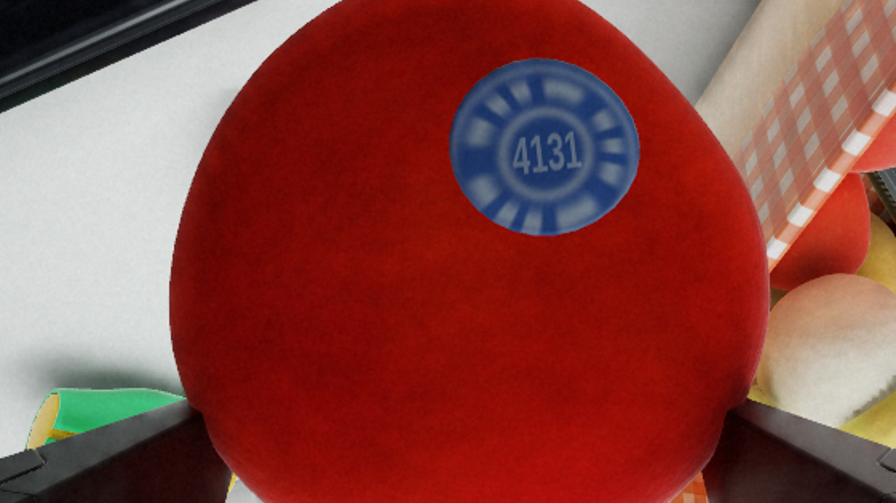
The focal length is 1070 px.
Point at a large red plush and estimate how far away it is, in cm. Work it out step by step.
Location: (486, 384)
Edge pixels: (169, 282), (769, 282)
Span in pixels = 769 - 169 = 600 px
Actual span ≈ 7.3 cm
Distance from the camera = focal length × actual span / span in pixels = 1070 × 7.3 / 600 = 13.0 cm
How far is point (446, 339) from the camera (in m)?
0.118
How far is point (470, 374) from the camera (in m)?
0.119
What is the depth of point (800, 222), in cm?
23.9
